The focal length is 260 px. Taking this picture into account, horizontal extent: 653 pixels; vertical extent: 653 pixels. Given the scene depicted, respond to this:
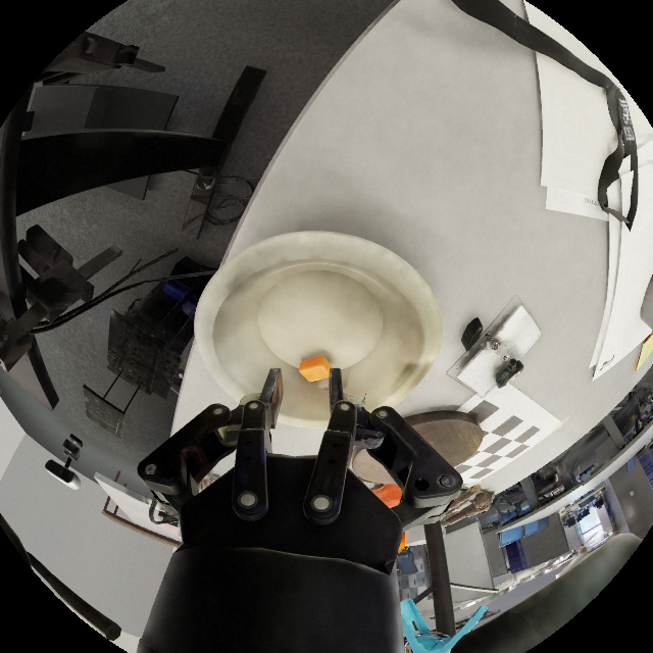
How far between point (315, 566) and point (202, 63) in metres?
1.112

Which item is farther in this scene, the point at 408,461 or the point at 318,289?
the point at 318,289

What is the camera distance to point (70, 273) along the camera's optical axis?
175 mm

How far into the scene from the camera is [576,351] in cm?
20.9

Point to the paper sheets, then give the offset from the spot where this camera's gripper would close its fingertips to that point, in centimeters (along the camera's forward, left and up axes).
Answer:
(578, 167), offset (-6.9, -20.3, 15.5)

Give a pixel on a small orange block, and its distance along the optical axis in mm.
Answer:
(316, 368), 195 mm

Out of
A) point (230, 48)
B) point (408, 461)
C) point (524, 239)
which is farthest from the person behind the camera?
point (230, 48)

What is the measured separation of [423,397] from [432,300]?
14.0 centimetres

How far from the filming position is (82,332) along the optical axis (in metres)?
1.129

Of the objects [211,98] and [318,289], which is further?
[211,98]

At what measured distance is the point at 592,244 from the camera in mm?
139

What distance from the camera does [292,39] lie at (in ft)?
1.530

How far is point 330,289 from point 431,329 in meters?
0.069

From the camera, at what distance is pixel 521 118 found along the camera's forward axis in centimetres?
9.8

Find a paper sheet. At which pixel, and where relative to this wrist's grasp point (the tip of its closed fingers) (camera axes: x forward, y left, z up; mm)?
(612, 270), offset (-28, -301, 92)

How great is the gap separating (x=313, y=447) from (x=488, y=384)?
0.206 metres

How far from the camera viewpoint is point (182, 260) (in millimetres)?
865

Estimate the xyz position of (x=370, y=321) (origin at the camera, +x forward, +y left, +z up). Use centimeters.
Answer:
(18.5, -3.2, 0.3)

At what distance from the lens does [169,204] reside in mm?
785

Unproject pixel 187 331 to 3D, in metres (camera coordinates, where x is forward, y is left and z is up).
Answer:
(0.811, 0.474, -0.016)
